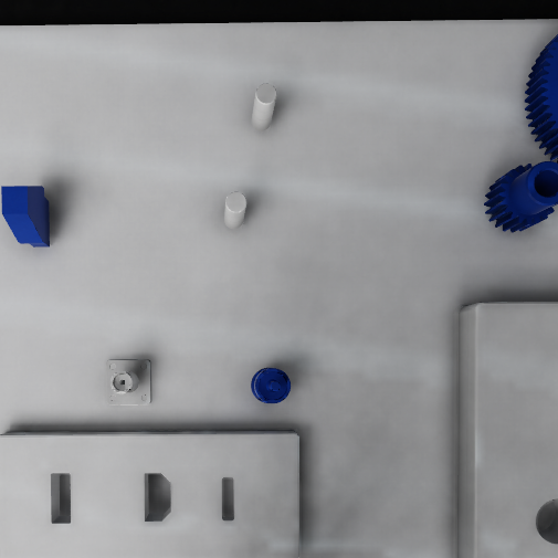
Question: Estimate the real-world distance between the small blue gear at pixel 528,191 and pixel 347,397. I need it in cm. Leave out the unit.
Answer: 9.5

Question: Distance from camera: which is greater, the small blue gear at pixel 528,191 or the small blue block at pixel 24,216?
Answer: small blue gear

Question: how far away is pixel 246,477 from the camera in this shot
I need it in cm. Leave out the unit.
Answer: 17.4

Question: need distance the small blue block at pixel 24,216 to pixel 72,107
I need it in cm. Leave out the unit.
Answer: 5.7

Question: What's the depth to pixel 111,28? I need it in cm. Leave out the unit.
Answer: 21.1

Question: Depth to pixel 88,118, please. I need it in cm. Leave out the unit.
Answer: 20.3

